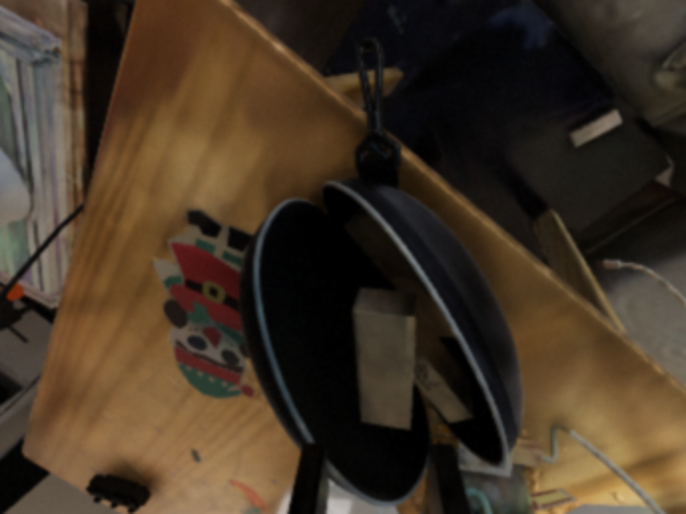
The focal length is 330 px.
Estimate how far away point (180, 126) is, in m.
0.164
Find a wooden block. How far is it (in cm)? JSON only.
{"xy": [381, 325], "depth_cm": 12.6}
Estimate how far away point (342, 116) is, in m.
0.145
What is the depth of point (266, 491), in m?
0.316
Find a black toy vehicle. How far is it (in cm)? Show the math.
Position in the image: (130, 489)
Endpoints: (89, 484), (146, 502)
Size in the image = √((146 - 89)² + (502 - 484)²) = 60 px
Real size ≈ 7.1 cm
Depth = focal length · real size / size in the image = 330 · 7.1 / 60 = 39.0 cm
